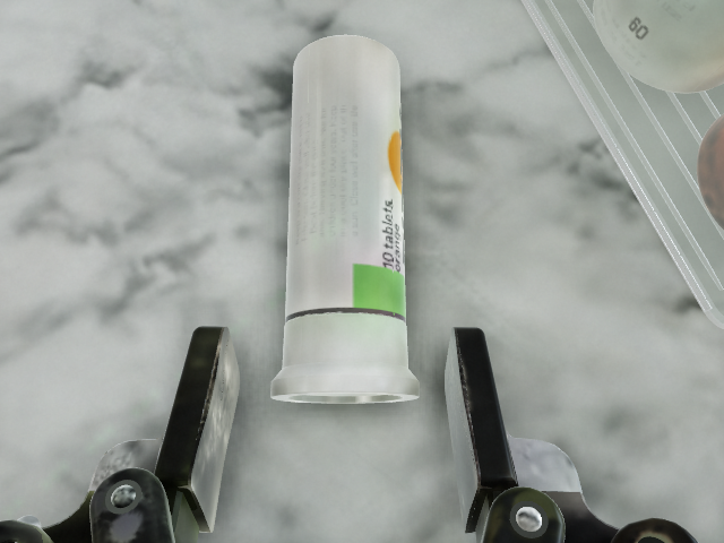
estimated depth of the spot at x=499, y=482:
105 mm
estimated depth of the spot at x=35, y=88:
168 mm
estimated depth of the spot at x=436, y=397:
157 mm
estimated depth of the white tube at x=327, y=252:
133 mm
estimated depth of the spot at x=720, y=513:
157 mm
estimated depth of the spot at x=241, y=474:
148 mm
